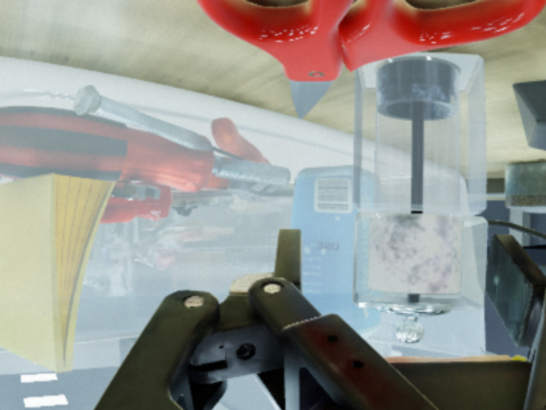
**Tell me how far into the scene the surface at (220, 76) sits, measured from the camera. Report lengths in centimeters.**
18.2

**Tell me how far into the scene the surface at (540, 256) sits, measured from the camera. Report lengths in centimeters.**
56.8

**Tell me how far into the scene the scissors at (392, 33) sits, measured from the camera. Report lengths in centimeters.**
11.2

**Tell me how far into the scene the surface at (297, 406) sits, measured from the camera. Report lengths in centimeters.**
10.2

